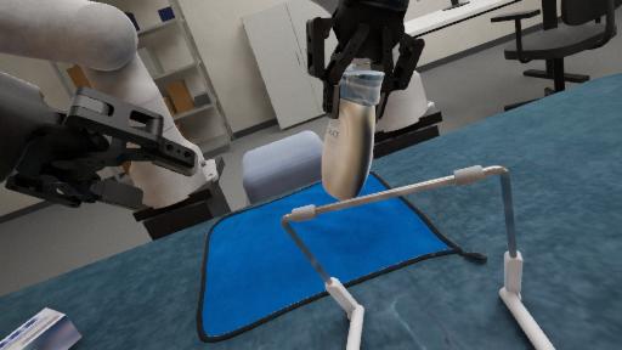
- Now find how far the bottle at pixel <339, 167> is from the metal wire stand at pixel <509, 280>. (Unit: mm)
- Approximately 196 millimeters.
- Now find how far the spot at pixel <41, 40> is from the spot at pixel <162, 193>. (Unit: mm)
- Approximately 330 millimeters.
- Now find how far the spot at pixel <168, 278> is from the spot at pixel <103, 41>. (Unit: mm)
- Approximately 392 millimeters.
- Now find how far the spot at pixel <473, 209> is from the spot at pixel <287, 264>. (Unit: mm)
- Approximately 242 millimeters.
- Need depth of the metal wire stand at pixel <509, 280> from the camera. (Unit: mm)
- Approximately 306 millimeters.
